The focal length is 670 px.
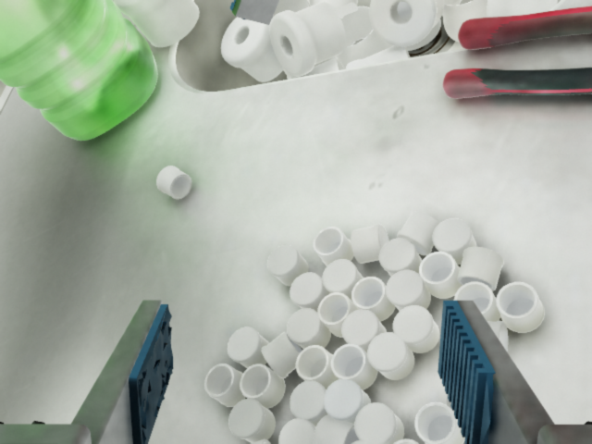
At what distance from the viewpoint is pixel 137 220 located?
0.493 meters

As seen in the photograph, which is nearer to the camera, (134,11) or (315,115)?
(315,115)

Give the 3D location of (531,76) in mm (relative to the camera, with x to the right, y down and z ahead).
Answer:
(135, -83, 382)

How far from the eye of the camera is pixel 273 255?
15.66 inches

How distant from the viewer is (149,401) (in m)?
0.169

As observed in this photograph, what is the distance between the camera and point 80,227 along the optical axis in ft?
1.704

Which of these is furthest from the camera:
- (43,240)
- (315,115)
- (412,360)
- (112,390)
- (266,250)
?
(43,240)

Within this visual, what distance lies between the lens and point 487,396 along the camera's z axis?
0.158 meters

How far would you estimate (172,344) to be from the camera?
419 mm

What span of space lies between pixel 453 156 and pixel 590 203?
0.274 ft

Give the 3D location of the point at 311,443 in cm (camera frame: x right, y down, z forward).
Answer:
(0.7, 10.8, 32.7)

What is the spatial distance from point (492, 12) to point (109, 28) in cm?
31.2

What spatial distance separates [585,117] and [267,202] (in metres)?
0.200

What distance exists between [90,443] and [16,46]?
0.424 meters

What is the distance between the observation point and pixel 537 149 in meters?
0.374

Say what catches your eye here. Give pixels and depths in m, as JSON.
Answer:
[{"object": "small white cylinder", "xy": [381, 417], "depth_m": 0.318}]

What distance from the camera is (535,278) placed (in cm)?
33.7

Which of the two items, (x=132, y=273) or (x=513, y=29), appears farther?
(x=132, y=273)
